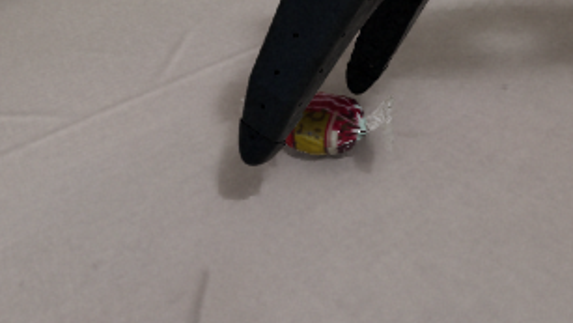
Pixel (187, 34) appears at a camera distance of 10.5 in.
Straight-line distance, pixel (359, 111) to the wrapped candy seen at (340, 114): 0.3 in.
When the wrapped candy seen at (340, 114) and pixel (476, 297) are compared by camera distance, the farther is the wrapped candy seen at (340, 114).
